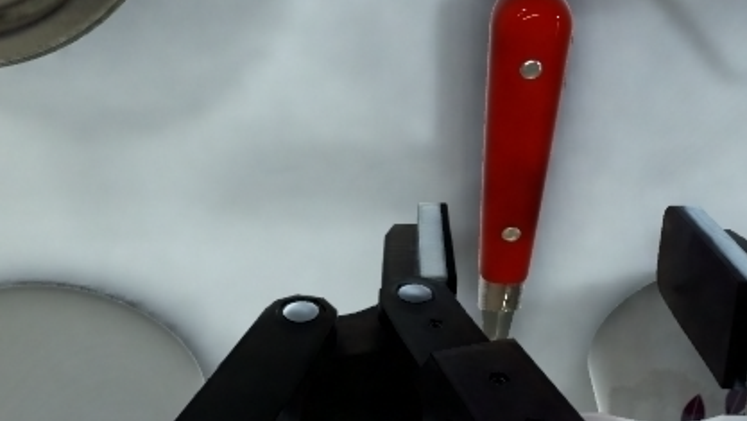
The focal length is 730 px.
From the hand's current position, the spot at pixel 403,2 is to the left.
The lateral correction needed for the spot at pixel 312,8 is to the left.
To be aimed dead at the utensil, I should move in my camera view up.
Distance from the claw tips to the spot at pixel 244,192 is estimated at 3 inches.
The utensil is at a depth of 7 inches.
